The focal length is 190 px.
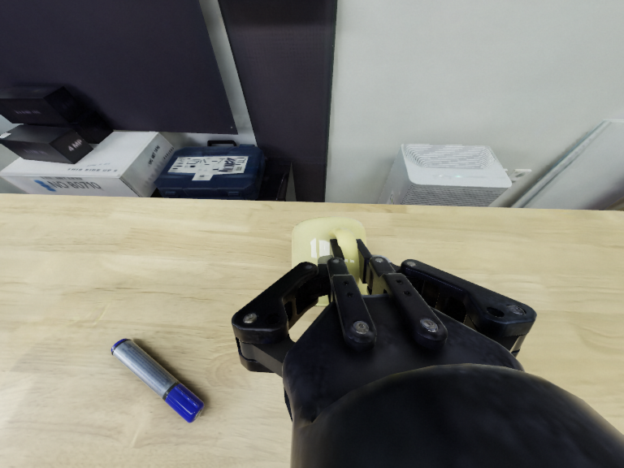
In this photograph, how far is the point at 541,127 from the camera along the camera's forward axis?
753mm

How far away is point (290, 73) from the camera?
633 mm

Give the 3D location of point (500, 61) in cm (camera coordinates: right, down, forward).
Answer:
(58.7, -53.8, 59.6)

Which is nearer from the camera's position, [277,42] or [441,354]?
[441,354]

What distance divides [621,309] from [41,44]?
1.408 meters

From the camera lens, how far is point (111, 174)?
0.616 metres

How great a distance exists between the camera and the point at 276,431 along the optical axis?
19.2 cm

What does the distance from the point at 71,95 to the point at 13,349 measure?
0.865 m

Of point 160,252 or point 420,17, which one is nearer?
point 160,252

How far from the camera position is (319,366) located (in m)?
0.064

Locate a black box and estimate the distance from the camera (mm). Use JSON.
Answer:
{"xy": [32, 137], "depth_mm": 602}

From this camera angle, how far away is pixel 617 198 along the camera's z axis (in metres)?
0.939

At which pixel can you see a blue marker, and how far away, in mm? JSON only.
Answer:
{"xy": [131, 359], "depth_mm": 211}

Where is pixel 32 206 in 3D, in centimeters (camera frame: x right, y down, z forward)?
(-53.0, -5.1, 36.2)

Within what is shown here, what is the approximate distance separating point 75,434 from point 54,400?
0.158ft

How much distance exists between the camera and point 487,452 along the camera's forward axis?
2.7 centimetres

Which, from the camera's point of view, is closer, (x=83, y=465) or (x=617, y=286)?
(x=83, y=465)

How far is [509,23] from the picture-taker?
1.741 ft

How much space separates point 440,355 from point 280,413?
211 millimetres
